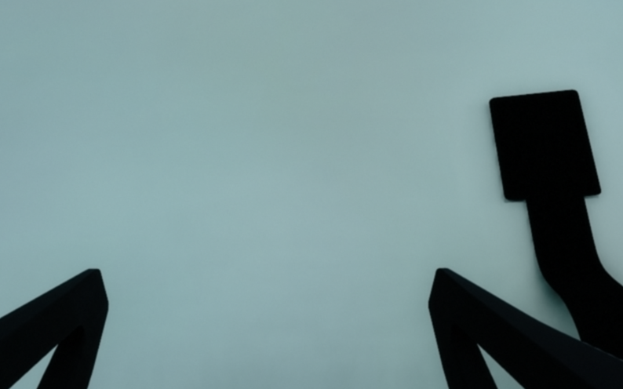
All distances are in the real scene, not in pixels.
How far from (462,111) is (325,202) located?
0.234 feet

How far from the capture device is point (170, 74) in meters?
0.220

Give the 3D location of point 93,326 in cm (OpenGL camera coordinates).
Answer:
(-5.5, -3.4, -10.5)

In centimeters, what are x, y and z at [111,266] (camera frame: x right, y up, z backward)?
(-9.4, -3.4, -19.3)

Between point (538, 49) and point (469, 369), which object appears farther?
point (538, 49)

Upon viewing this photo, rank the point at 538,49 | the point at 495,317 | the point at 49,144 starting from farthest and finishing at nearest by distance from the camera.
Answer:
the point at 49,144 > the point at 538,49 > the point at 495,317

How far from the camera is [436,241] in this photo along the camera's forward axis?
0.175 meters

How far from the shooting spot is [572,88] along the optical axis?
18.5 cm

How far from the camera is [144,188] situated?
20.3 centimetres

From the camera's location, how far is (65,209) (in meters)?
0.206

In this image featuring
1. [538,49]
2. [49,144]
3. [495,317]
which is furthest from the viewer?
[49,144]

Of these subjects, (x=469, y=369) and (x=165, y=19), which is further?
(x=165, y=19)

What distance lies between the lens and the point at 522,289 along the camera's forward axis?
165 millimetres

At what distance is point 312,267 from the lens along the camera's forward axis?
7.06 inches

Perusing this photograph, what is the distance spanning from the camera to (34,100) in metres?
0.230

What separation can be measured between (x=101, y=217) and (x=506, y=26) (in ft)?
0.686

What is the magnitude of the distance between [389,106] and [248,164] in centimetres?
7.0

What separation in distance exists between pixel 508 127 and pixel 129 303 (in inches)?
7.08

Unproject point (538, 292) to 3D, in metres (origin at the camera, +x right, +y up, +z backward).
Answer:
(0.083, -0.036, -0.164)

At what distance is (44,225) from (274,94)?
0.435 feet

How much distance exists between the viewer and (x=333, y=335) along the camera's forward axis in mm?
170

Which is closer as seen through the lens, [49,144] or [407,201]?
[407,201]

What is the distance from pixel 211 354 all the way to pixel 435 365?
0.289 feet
